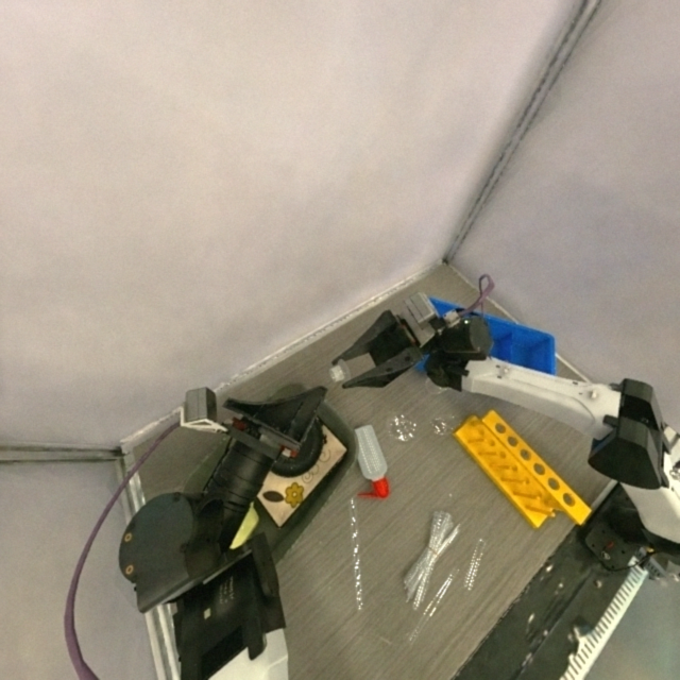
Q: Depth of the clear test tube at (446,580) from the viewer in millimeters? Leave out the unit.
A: 450
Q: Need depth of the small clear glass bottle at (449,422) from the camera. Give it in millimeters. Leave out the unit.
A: 574
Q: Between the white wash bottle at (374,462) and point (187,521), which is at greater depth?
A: white wash bottle at (374,462)
